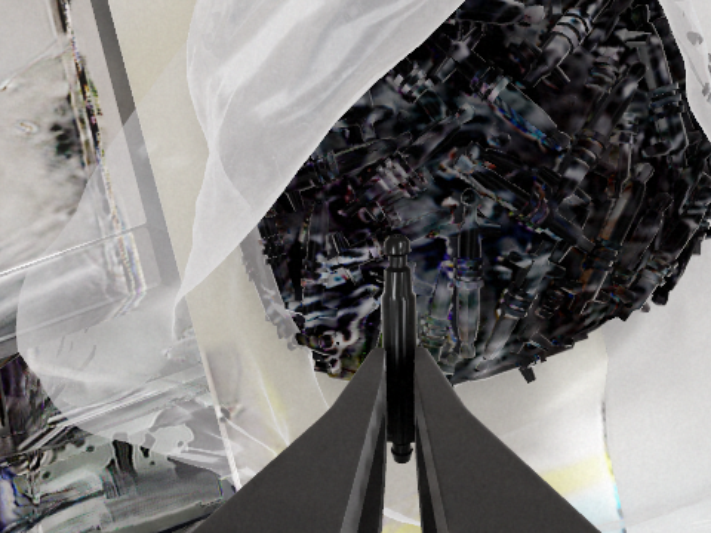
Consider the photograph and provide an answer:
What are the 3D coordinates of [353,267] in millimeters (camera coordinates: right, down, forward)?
(-1, 0, 173)

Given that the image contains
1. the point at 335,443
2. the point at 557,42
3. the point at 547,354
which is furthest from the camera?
the point at 547,354

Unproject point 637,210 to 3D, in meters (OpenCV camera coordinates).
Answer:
(0.099, -0.019, 0.155)

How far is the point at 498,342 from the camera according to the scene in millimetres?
172

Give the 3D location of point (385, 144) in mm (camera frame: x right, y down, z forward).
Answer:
(11, -44, 164)

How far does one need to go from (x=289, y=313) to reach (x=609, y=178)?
0.425 feet

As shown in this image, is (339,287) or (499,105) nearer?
(499,105)

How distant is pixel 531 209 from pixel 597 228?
28 mm

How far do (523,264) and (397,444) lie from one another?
80mm

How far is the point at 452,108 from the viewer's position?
0.530ft

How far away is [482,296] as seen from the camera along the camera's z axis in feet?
0.552

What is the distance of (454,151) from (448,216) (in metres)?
0.023

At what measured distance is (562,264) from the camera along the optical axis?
0.162 m

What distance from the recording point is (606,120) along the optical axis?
0.150 m

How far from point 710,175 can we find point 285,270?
0.165m

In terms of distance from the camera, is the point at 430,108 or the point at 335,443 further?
the point at 430,108

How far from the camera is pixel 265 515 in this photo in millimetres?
53

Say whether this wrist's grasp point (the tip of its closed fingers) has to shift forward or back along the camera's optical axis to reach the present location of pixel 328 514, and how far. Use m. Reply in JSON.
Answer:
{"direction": "back", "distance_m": 0.062}

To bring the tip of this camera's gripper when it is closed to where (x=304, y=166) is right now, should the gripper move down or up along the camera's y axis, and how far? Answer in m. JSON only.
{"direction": "up", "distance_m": 0.062}

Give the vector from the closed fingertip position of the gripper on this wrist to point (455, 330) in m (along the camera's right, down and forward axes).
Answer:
(0.027, 0.000, 0.060)

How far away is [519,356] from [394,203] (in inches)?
3.03

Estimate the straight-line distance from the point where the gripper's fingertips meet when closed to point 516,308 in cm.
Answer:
7.0

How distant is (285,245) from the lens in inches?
7.20

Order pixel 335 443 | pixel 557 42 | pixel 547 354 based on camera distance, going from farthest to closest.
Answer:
1. pixel 547 354
2. pixel 557 42
3. pixel 335 443

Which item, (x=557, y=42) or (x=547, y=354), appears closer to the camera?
(x=557, y=42)

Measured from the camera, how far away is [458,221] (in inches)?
6.48

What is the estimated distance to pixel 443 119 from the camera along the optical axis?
0.529 ft
